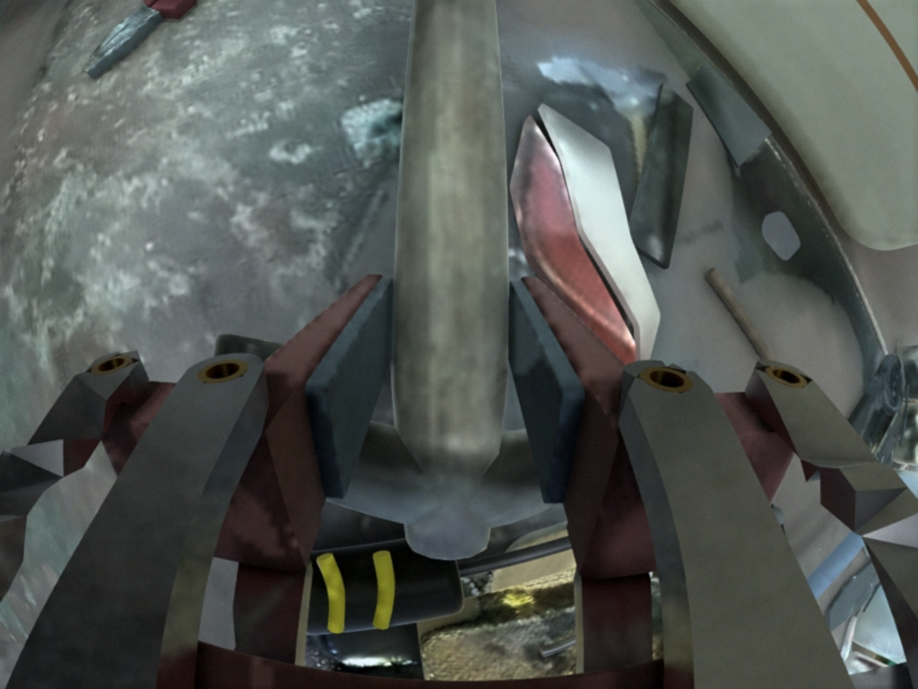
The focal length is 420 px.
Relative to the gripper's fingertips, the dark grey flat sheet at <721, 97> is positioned 0.174 m to the right, 0.106 m up and 0.149 m forward.
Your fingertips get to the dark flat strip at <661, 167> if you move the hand 0.106 m to the right, 0.048 m up and 0.105 m forward.
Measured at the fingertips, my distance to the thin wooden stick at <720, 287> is 0.160 m.
